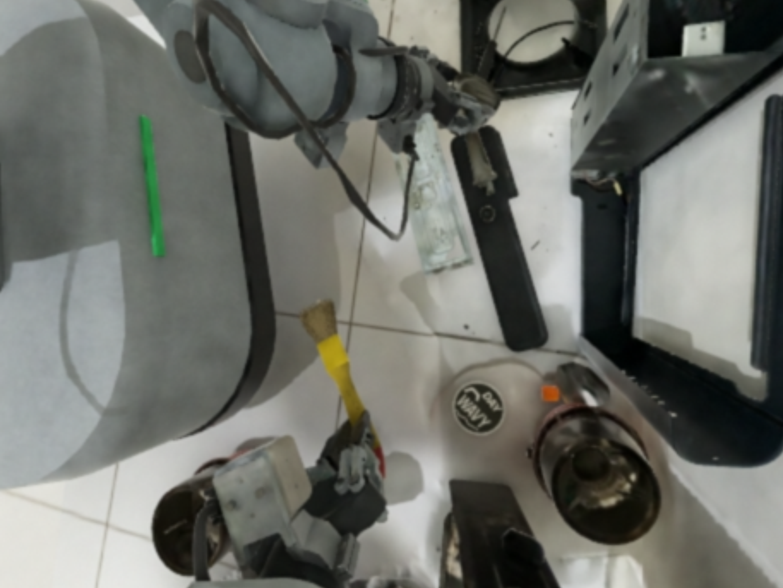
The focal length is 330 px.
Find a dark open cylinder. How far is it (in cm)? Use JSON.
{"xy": [603, 456], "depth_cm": 38.2}
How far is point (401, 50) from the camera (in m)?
0.278
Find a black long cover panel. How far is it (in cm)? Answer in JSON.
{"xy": [523, 324], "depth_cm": 47.7}
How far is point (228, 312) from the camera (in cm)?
41.8
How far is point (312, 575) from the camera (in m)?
0.182
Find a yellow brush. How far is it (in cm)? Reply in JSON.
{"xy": [328, 336], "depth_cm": 36.1}
